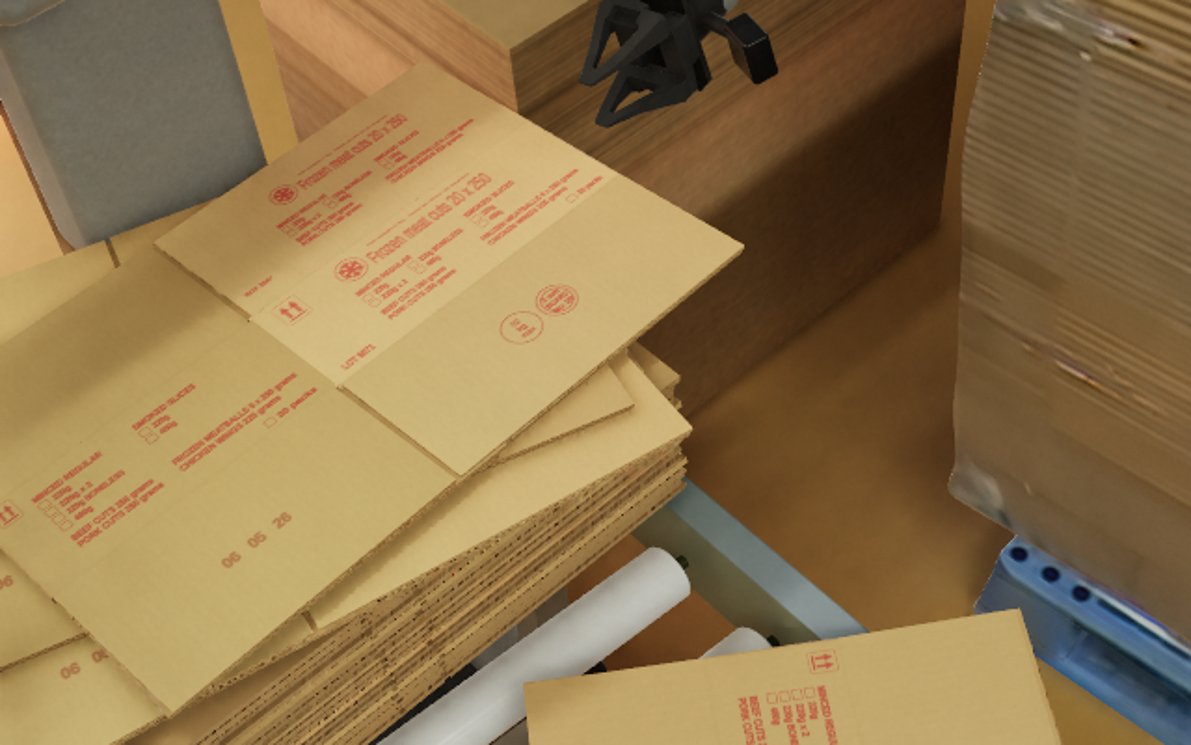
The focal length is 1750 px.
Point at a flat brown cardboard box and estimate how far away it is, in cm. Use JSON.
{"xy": [283, 440], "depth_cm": 121.2}
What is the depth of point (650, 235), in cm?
131.7
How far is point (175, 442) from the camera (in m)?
1.221
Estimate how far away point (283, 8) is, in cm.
213.6
